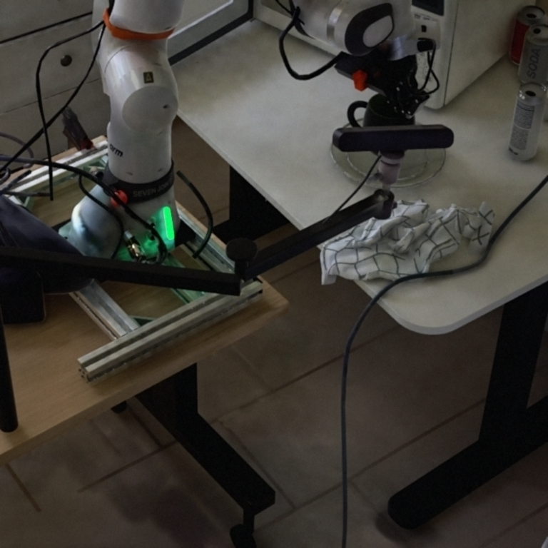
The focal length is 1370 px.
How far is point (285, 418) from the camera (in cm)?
323.7
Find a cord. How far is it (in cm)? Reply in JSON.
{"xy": [196, 252], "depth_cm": 240.1}
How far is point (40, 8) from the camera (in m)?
3.508
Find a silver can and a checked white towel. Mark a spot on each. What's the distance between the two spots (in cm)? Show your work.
Silver can: pixel (525, 136), depth: about 271.8 cm
Checked white towel: pixel (422, 232), depth: about 252.2 cm
Gap across the image: about 29.9 cm
Depth gap = 271.8 - 252.2 = 19.6 cm
Total distance = sqrt(gap across the image^2 + depth gap^2) = sqrt(29.9^2 + 19.6^2) = 35.8 cm
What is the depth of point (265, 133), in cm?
280.8
